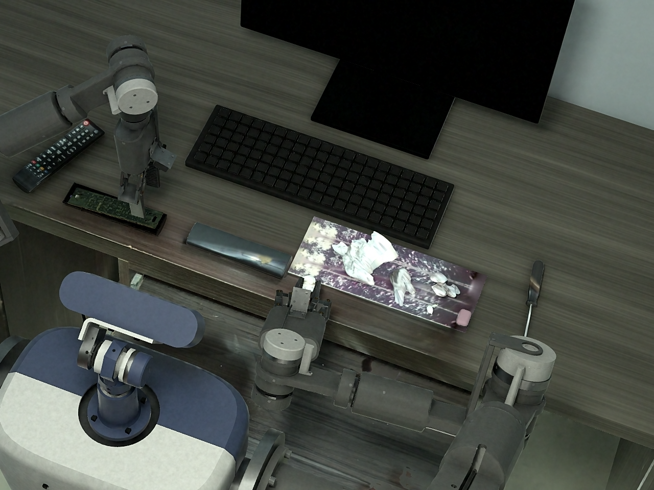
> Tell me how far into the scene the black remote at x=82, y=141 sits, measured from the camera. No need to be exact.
2.6 metres
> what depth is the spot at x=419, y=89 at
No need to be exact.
2.7 metres
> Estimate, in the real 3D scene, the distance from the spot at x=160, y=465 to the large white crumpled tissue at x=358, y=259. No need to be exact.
0.9 metres
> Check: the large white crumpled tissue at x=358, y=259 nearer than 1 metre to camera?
no
